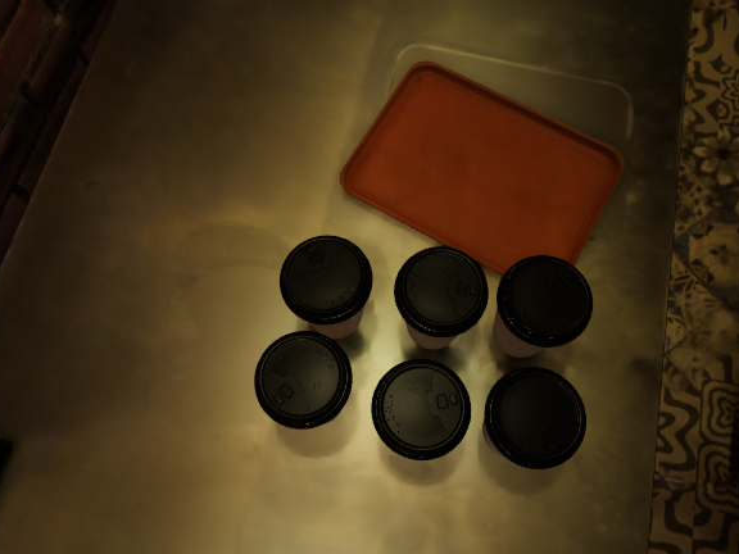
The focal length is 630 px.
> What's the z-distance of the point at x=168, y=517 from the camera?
26.8 inches
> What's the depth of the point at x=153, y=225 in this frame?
31.1 inches
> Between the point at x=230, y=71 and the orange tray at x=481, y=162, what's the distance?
14.3 inches
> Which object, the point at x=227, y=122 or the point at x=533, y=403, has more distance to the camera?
The point at x=227, y=122
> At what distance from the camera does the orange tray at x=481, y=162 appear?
31.6 inches
